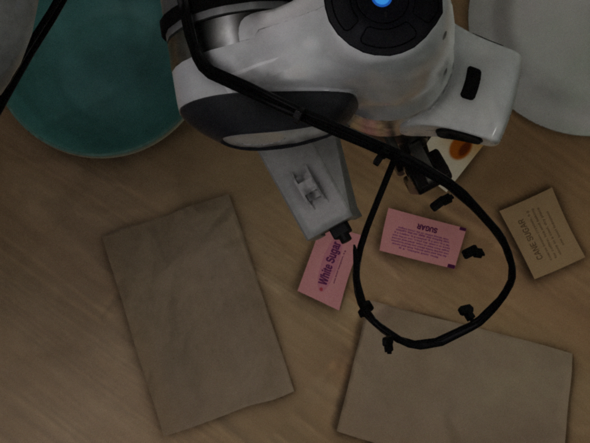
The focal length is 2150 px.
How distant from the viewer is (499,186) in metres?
1.686

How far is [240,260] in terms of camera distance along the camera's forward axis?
168.1 centimetres

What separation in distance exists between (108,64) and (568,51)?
364 millimetres

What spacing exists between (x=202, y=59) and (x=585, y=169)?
0.484 meters

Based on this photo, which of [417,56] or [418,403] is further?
[418,403]

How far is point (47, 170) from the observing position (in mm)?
1707

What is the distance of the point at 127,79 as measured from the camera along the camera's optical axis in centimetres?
171.2

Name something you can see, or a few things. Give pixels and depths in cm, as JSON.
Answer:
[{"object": "paper", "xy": [203, 358], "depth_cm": 166.9}, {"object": "pink packet", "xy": [416, 241], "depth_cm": 167.6}, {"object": "small tan packet", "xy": [546, 221], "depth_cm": 167.3}]

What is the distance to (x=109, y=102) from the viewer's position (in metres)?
1.710

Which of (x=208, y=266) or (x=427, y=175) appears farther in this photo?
(x=208, y=266)

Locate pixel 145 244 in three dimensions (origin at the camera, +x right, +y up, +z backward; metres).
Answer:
(-0.117, -0.018, -1.690)

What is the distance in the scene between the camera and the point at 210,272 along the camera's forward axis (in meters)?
1.681

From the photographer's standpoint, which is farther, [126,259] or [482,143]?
[126,259]

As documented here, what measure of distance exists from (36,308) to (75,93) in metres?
0.174

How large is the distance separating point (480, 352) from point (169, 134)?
30.0 cm

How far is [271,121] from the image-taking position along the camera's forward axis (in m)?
1.312

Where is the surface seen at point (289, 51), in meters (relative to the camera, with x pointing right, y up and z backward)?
(-0.003, 0.101, -1.289)

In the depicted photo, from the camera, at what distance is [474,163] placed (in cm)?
169.0
